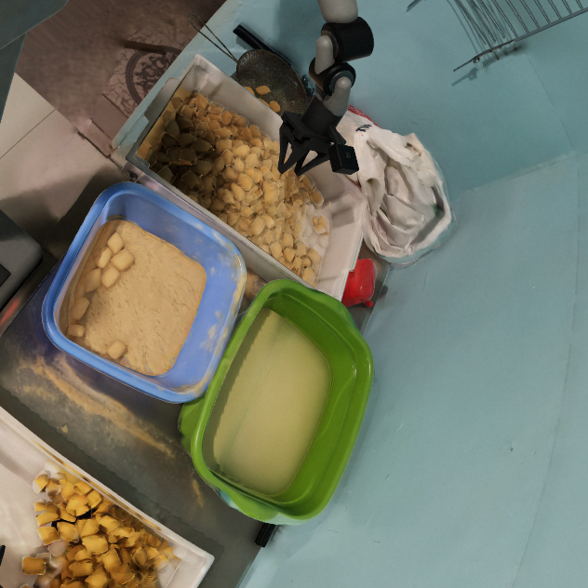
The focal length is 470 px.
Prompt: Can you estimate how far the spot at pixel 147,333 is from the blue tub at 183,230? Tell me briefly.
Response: approx 0.178m

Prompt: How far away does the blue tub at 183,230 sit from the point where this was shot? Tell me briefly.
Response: Maybe 0.736m.

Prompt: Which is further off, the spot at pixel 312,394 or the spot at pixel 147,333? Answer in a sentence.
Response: The spot at pixel 312,394 is further away.

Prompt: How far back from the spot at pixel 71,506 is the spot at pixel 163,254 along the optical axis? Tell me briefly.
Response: Estimated 0.177m.

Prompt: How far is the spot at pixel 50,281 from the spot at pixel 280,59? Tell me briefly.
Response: roughly 0.743m

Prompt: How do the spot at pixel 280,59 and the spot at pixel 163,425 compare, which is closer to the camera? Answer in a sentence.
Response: The spot at pixel 163,425 is the nearer one.

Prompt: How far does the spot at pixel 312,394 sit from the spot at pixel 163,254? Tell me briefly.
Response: Estimated: 0.389m.

